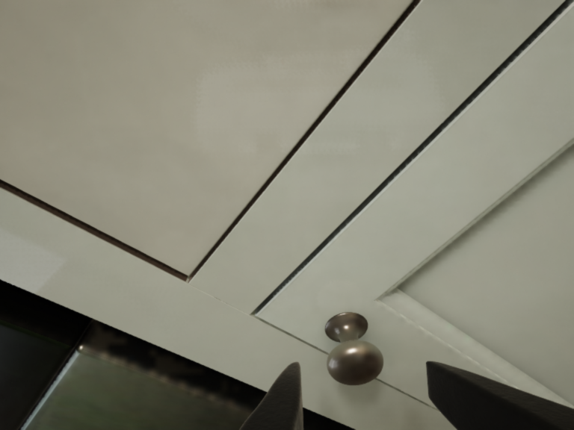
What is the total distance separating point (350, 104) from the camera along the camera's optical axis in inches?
4.96

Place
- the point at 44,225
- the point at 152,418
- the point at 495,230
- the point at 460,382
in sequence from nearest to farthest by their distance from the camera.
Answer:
the point at 460,382
the point at 44,225
the point at 495,230
the point at 152,418

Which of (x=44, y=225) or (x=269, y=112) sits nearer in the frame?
(x=269, y=112)

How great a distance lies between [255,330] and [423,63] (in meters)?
0.16

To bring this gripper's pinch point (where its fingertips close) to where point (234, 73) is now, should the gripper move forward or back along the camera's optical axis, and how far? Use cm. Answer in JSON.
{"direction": "back", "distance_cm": 1.9}

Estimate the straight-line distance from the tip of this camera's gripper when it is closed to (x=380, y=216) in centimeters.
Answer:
7.3

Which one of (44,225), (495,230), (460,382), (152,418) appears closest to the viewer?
(460,382)

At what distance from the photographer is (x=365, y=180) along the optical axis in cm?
14.2

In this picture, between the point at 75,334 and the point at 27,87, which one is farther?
the point at 75,334

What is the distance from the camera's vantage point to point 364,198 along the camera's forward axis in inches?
5.78

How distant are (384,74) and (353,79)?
0.01 meters

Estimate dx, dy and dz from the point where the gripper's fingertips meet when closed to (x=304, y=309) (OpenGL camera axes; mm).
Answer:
(-25, 18, -42)

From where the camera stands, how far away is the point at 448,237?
0.522 ft

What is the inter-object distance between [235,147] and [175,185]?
0.109 ft

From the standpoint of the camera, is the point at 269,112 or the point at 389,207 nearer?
the point at 269,112

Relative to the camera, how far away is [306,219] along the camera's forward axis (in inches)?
5.97

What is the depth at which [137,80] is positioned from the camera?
0.12 m

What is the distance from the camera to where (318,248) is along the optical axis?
0.542ft

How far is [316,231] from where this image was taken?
15.5cm

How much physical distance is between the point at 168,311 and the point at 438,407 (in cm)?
14.1

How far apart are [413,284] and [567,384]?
0.18 meters

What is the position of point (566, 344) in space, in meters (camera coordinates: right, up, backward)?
(0.195, -0.090, -0.219)

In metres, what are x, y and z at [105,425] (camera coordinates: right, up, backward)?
(-0.131, -0.152, -0.227)

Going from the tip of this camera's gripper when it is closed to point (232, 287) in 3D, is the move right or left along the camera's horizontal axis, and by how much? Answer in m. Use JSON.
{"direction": "left", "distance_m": 0.065}

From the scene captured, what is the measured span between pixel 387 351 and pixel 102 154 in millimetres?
195

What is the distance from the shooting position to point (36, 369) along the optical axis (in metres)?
0.19

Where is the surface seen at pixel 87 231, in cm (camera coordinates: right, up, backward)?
(-9.7, -0.8, -15.2)
